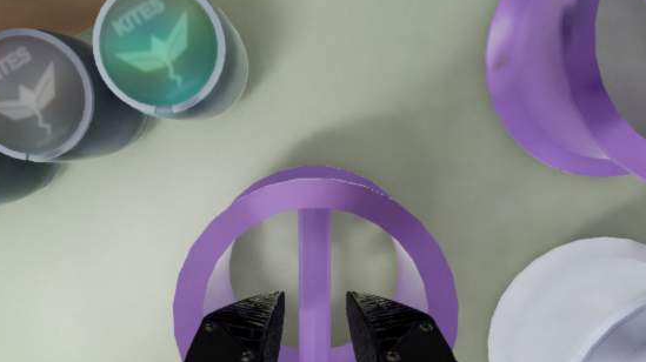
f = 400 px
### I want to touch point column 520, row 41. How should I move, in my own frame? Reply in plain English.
The move is 0.108 metres right, 0.130 metres up and 0.027 metres forward.

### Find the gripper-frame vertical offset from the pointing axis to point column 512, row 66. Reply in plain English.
About 0.118 metres up.

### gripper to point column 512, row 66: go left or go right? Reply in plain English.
The answer is right.

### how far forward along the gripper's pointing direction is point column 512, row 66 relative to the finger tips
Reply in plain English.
It's 0.035 metres.

